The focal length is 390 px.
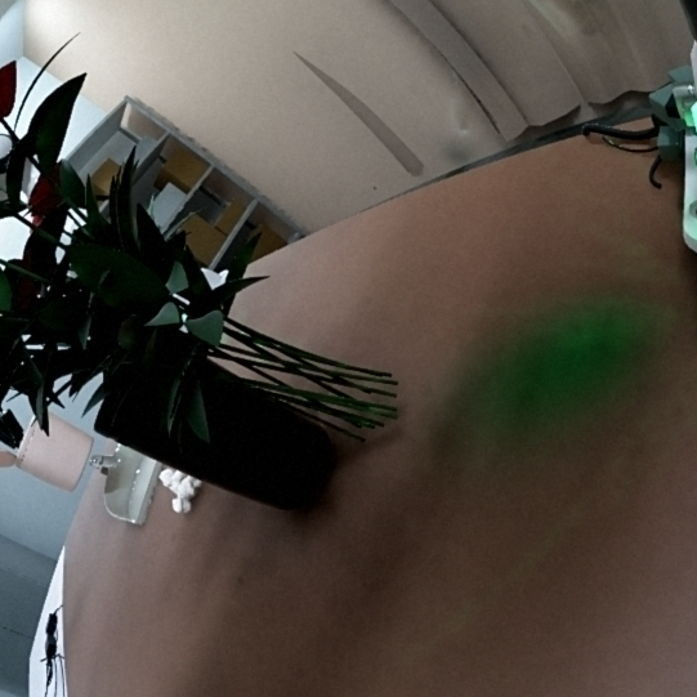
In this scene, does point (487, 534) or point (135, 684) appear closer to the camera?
point (487, 534)

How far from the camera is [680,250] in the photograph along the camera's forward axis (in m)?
0.173

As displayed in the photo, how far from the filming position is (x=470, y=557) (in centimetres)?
18.6

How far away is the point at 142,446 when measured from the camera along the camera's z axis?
23.4cm

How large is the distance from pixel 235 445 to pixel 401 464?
0.382 ft

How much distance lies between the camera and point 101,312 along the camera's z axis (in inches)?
6.76

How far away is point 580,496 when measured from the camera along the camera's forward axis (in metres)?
0.161

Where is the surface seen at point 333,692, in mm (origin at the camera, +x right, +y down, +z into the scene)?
(-8, 222, 183)

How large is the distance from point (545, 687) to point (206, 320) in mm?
247

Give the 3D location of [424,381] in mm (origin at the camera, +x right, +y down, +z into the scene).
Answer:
(57, 25, 287)

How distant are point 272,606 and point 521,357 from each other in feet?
0.879

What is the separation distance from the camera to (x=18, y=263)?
0.186 metres

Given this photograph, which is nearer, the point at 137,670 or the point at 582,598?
the point at 582,598

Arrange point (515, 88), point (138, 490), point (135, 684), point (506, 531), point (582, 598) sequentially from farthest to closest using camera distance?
1. point (515, 88)
2. point (138, 490)
3. point (135, 684)
4. point (506, 531)
5. point (582, 598)

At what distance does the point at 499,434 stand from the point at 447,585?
9.3cm

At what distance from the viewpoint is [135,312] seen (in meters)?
0.179

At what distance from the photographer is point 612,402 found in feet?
0.567

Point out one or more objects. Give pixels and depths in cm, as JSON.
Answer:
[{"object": "dustpan", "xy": [134, 476], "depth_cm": 71.1}, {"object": "white crumpled paper", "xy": [187, 490], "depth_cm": 45.4}, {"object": "small bin", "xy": [68, 461], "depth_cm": 56.2}, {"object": "red flowers", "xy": [128, 284], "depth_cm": 16.7}]
